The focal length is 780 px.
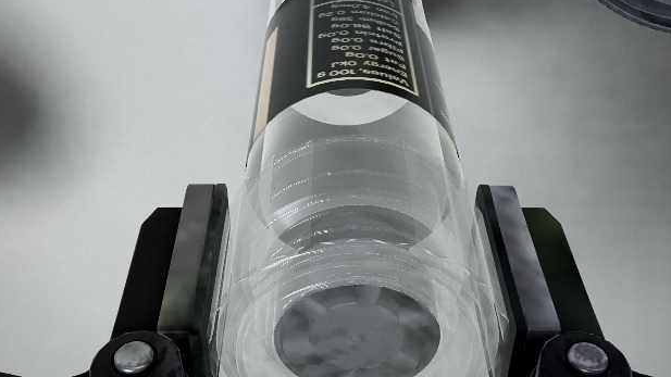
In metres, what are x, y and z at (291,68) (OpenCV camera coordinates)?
(-0.009, -0.024, 0.156)

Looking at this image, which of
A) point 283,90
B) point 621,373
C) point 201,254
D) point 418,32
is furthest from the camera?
point 418,32

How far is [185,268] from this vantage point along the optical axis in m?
0.120

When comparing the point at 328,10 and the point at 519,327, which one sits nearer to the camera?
the point at 519,327

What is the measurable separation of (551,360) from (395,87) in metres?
0.062

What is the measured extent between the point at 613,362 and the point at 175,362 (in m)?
0.058

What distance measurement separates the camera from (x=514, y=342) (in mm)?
114

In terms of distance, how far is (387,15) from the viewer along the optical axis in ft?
0.561

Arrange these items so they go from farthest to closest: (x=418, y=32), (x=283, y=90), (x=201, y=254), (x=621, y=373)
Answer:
(x=418, y=32) > (x=283, y=90) > (x=201, y=254) > (x=621, y=373)

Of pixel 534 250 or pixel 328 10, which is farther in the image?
pixel 328 10

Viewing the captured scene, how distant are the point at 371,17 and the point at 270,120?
37 millimetres

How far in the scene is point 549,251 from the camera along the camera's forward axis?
12.9cm

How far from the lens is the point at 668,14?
13.4cm

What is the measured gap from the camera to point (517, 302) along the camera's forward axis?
116 mm

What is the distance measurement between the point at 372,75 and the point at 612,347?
0.219 feet

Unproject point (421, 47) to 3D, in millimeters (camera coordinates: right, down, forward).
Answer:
(19, -31, 170)

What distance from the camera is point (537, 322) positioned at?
112 mm

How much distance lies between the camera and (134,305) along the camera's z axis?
0.118 metres

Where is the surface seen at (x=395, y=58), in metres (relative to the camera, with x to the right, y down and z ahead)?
(0.012, -0.026, 0.156)

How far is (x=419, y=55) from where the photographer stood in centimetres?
16.4

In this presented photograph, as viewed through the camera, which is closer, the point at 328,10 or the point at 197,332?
the point at 197,332

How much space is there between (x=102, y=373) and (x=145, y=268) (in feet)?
0.087

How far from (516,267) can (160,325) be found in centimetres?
5.5
